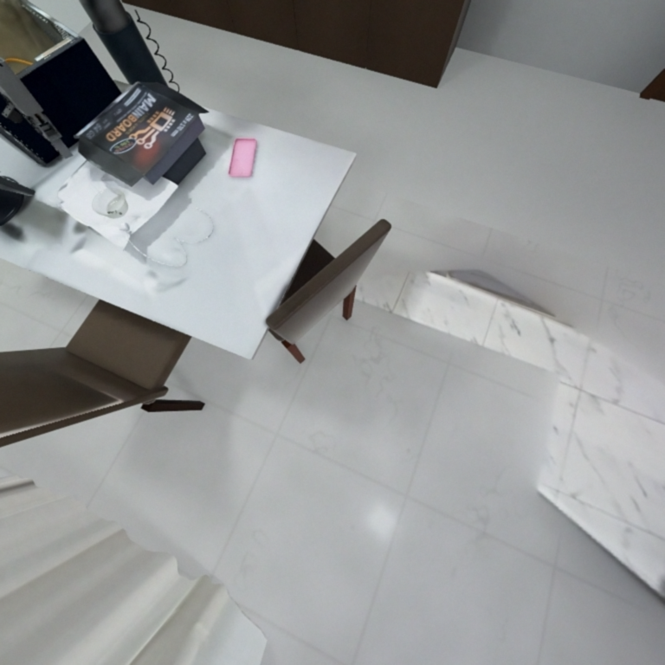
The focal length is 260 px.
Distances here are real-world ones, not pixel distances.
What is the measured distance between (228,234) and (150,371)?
0.614 metres

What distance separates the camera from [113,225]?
78.4cm

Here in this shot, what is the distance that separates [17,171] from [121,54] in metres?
0.648

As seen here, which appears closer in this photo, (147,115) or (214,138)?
(147,115)

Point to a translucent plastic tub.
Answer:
(112, 201)

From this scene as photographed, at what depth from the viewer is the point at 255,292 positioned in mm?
769

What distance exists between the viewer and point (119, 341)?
103.4cm

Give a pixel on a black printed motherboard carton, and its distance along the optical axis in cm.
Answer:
(122, 138), 78.5 cm

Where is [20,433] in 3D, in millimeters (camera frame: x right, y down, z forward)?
(-730, 236, 613)

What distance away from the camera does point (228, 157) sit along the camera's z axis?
0.908 m

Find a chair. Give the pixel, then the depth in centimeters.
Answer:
[300,309], 63.1 centimeters

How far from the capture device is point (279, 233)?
0.821m

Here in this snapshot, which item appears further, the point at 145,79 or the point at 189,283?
the point at 145,79

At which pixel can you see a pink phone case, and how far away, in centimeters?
(240, 152), 91.0 centimeters

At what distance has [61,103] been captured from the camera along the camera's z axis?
0.852 m

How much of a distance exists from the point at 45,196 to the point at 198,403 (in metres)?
0.998

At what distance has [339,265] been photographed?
2.102ft

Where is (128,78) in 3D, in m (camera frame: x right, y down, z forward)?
(-0.902, -1.124, 1.159)

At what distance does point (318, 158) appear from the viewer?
0.900 meters

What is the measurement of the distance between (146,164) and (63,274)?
0.416 m

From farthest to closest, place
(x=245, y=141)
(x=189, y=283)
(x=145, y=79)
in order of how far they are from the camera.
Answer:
(x=145, y=79) > (x=245, y=141) > (x=189, y=283)
